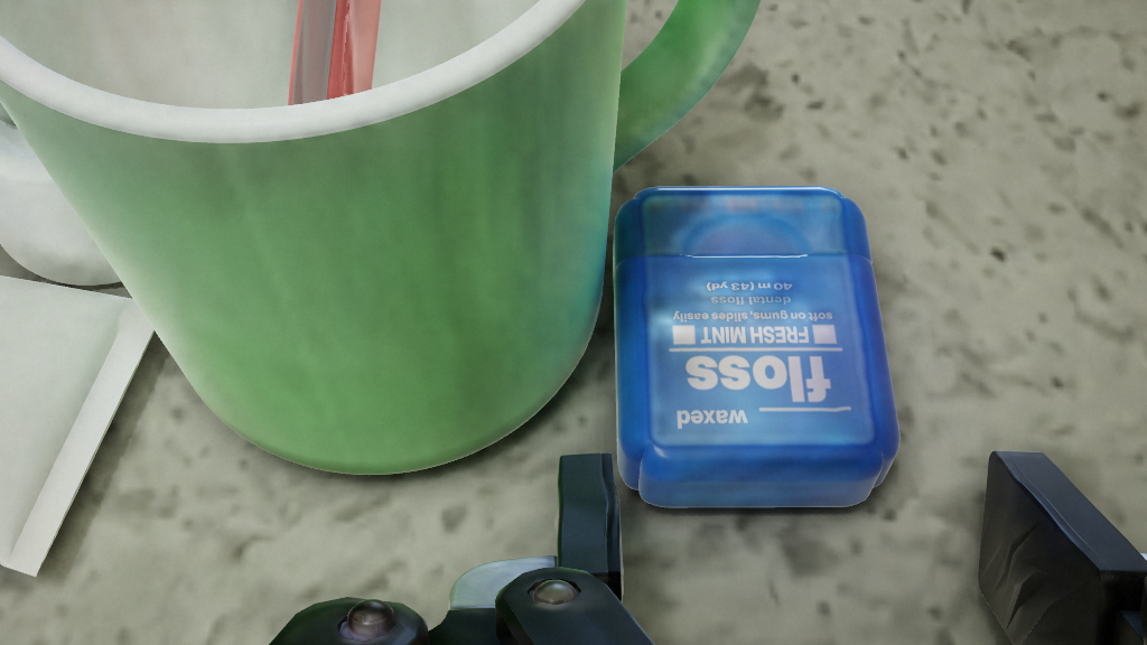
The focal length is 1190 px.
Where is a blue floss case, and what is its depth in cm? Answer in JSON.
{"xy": [780, 368], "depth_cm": 17.4}
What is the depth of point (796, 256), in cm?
18.5
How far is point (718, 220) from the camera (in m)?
0.189
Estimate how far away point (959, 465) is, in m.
0.184
